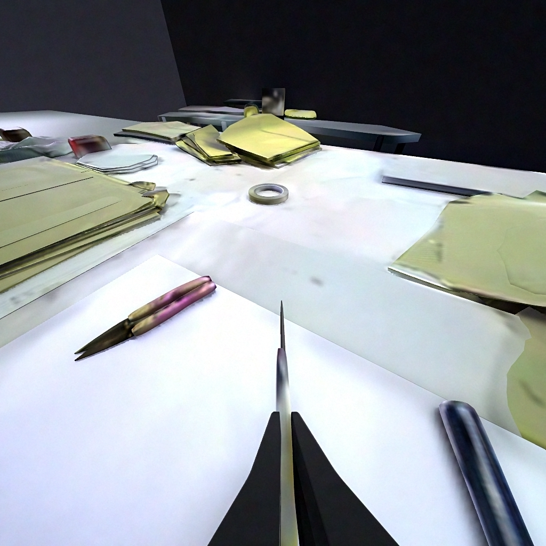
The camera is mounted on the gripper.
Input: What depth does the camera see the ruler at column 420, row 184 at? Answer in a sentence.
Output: I'd estimate 44.2 cm.
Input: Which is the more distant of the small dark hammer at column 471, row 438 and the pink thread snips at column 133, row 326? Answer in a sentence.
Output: The pink thread snips are more distant.
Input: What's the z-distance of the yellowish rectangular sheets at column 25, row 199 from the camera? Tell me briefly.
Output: Depth: 33.5 cm.
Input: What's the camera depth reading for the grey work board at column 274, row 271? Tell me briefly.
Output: Roughly 19.2 cm.
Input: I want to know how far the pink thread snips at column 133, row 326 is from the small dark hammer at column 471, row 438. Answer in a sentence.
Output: My estimate is 21.7 cm.
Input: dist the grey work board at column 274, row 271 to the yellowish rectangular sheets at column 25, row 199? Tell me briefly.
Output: Just about 50.1 cm.
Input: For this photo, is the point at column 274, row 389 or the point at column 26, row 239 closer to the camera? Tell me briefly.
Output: The point at column 274, row 389.
